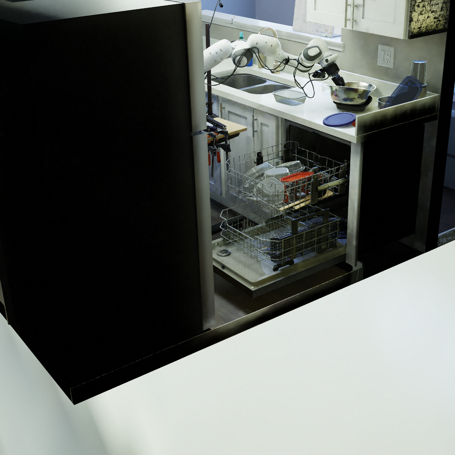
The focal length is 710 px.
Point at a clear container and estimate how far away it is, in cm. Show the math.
Pixel: (291, 94)
Opposite edges: (272, 93), (305, 100)
Span in the image = √((305 − 272)² + (100 − 93)²) = 34 px
Physical span ≈ 20.9 cm
Depth = focal length × physical span ÷ span in the image = 710 × 20.9 ÷ 34 = 436.4 cm
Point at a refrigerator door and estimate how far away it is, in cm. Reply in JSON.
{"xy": [190, 26], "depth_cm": 300.0}
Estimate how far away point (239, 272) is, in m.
3.93
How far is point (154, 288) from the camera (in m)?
3.36
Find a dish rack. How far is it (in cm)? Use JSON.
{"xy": [270, 220], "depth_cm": 445.8}
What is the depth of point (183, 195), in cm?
328.8
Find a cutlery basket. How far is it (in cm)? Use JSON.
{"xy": [325, 221], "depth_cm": 402.2}
